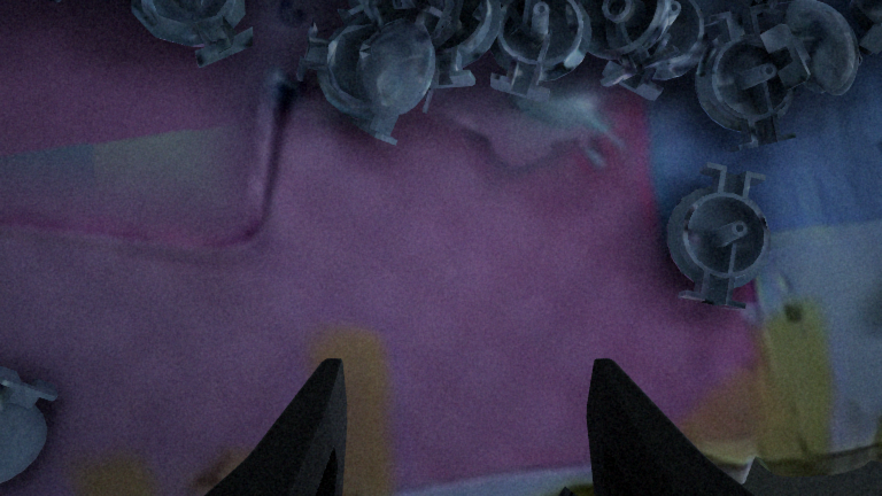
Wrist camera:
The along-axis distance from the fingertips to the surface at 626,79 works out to 7.6 cm.
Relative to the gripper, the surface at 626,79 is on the right.
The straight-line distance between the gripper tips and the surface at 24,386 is 10.5 cm.
